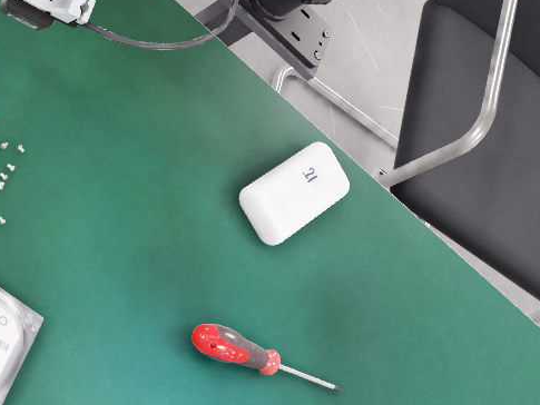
Q1. If you measured straight from the spot at column 8, row 361 to the white case near column 268, row 199 with a ruler, what would you get? A rough figure will do.
A1. ~0.4 m

Q2. Which has the larger depth value, the spot at column 371, row 126 or the white case near column 268, row 199?
A2. the spot at column 371, row 126

Q3. Which one's further back, the spot at column 380, row 96 or the spot at column 215, row 240?
A3. the spot at column 380, row 96

Q4. The spot at column 200, row 180 further away than the spot at column 518, row 75? Write 1 for yes and 0 for no.
A4. 0

Q5. which is deeper the spot at column 8, row 361 or the spot at column 349, row 309
A5. the spot at column 349, row 309

Q6. So how far is the spot at column 215, row 240 from the spot at column 371, row 126? A rough figure will do.
A6. ~1.4 m

